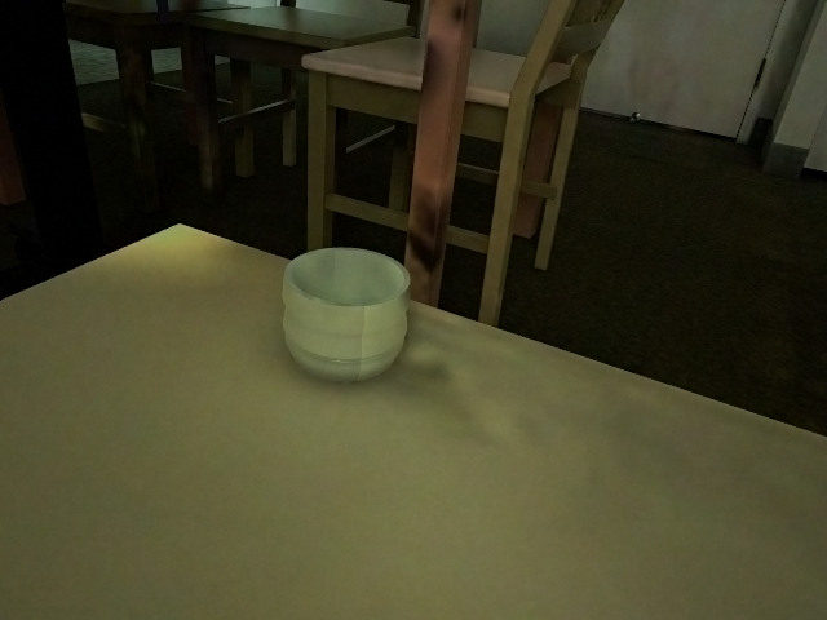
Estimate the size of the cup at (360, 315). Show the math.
Actual size ≈ 6.0 cm
Opposite edges: (284, 311), (406, 318)
Apparent size = sqrt((406 - 284)^2 + (318 - 311)^2) = 122 px
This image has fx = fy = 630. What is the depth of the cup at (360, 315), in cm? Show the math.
Distance = focal length * actual size / apparent size = 630 * 6.0 / 122 = 31.0 cm
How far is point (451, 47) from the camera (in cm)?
85.3
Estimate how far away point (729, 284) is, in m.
1.505
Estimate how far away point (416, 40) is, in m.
1.361
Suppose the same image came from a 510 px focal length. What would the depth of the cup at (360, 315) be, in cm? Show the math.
Distance = focal length * actual size / apparent size = 510 * 6.0 / 122 = 25.1 cm
